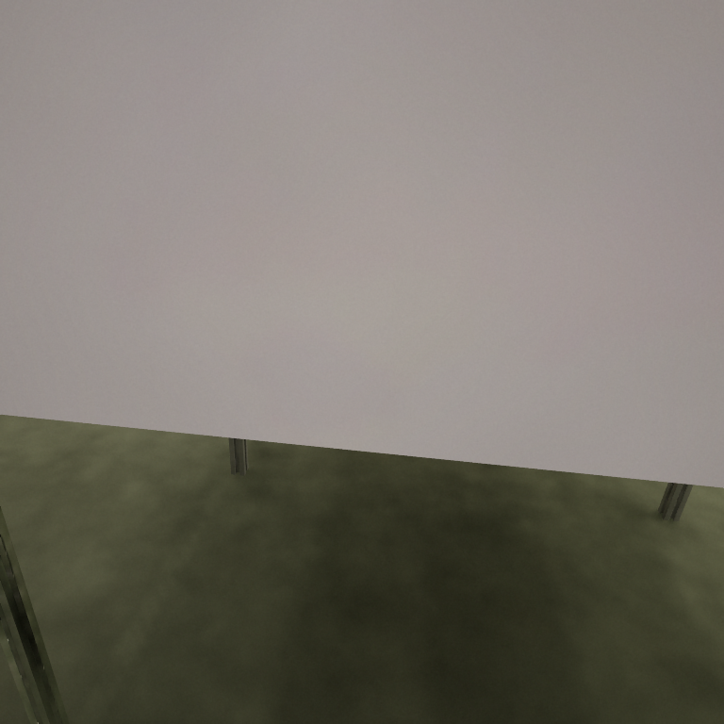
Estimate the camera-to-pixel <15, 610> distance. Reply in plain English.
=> The depth is 623 millimeters.
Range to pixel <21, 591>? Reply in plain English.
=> 629 millimeters or so.
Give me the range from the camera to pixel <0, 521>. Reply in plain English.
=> 585 millimeters from the camera.
